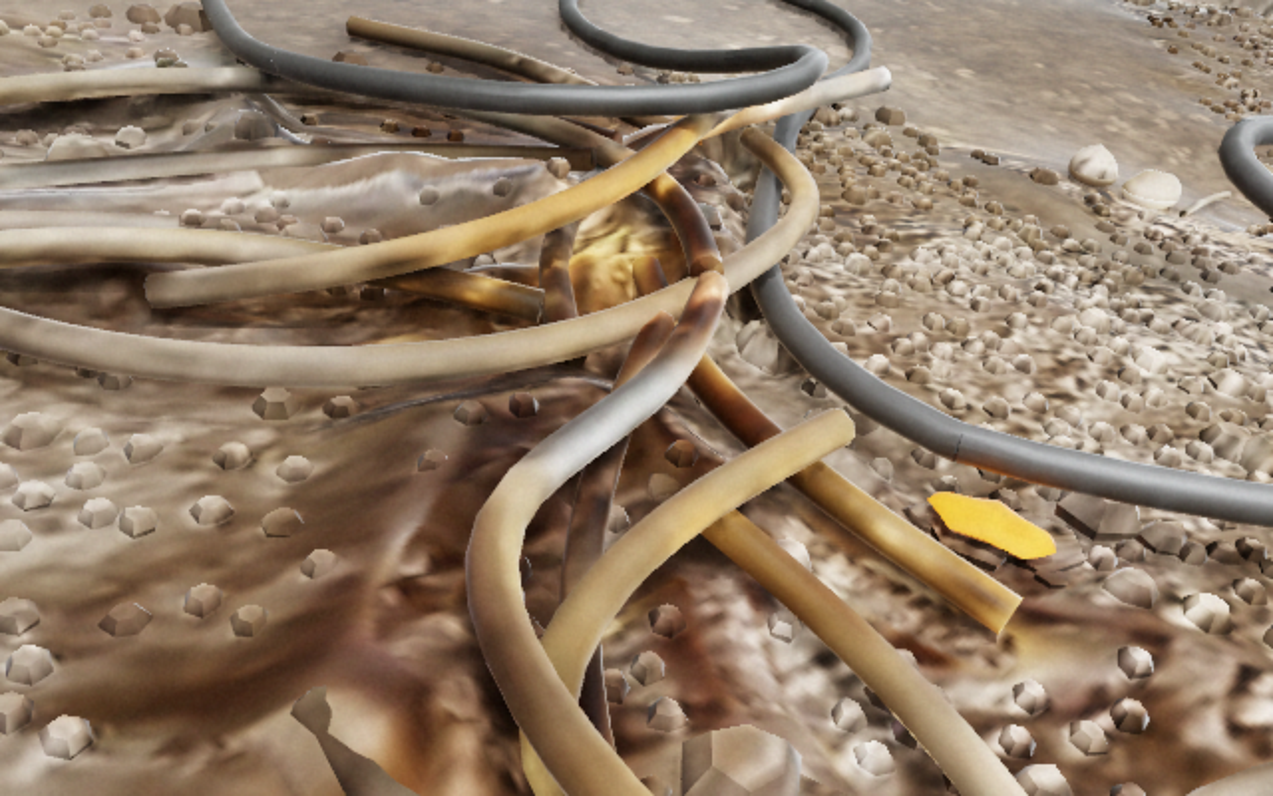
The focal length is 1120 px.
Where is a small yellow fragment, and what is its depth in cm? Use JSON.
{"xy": [963, 516], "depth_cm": 21.2}
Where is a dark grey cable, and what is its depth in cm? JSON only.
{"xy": [631, 100], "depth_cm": 27.5}
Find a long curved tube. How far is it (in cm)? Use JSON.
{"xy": [508, 627], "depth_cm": 14.3}
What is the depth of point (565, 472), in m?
0.178
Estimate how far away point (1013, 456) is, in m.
0.210
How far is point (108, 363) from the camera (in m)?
0.199
